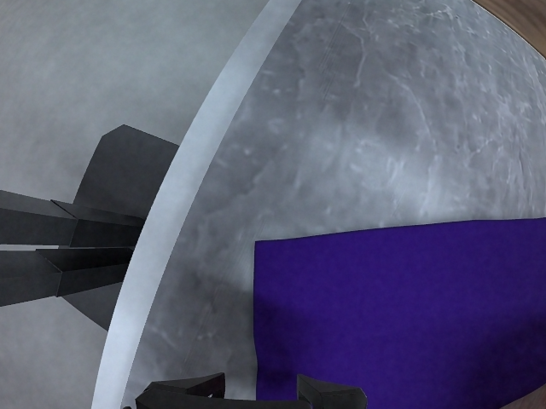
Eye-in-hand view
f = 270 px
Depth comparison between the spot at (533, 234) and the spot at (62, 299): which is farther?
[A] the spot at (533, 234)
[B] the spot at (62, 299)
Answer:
[B]
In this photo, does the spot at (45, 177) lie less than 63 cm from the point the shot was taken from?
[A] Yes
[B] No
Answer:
[B]
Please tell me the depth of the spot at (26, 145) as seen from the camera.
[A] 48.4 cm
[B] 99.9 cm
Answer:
[B]
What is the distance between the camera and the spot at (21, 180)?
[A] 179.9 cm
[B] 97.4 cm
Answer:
[B]
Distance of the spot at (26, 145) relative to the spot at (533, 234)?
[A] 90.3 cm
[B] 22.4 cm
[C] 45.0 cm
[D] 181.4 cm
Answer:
[D]
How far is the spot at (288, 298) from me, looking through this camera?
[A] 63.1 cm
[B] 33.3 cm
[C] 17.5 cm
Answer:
[C]
